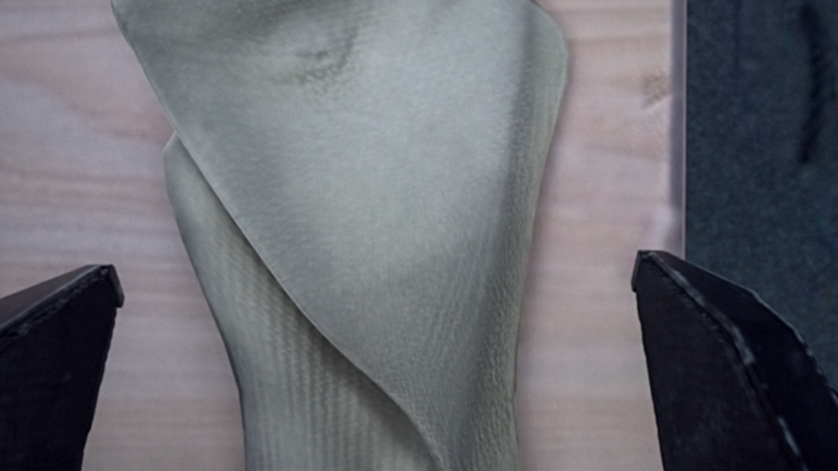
Closer to the TCP: pixel <167, 156> or pixel <423, 274>? Use a full sentence. Of pixel <167, 156> and pixel <423, 274>, the one closer to the gripper's fingertips is pixel <423, 274>.
Estimate the distance from the camera to pixel <363, 235>. Use a full sentence. The depth of pixel <363, 235> is 0.11 m.
